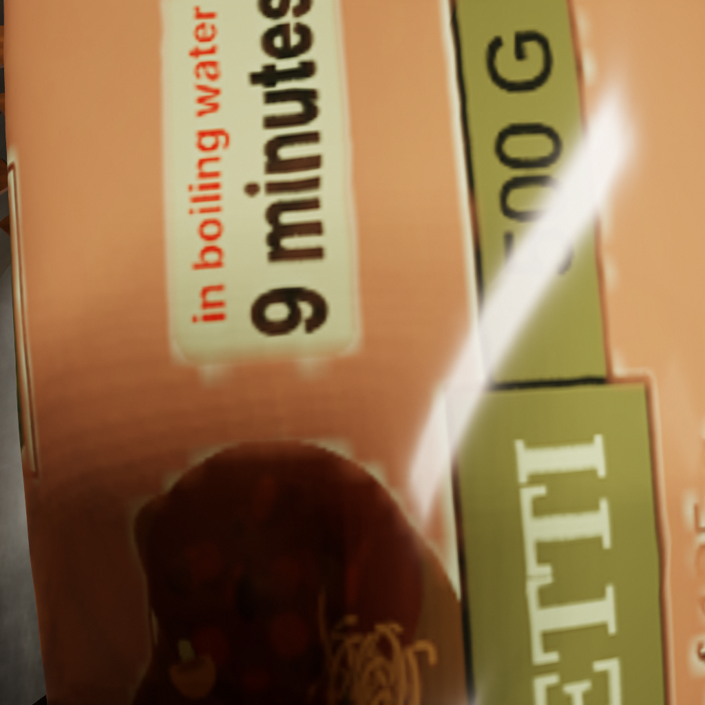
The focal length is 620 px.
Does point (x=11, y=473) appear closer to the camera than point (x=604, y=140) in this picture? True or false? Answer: False
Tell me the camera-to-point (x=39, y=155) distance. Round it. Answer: About 7 cm
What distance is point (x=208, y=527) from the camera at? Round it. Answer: About 6 cm
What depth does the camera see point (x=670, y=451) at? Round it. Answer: About 6 cm
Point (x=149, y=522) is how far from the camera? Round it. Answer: About 6 cm
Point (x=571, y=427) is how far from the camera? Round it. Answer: About 6 cm
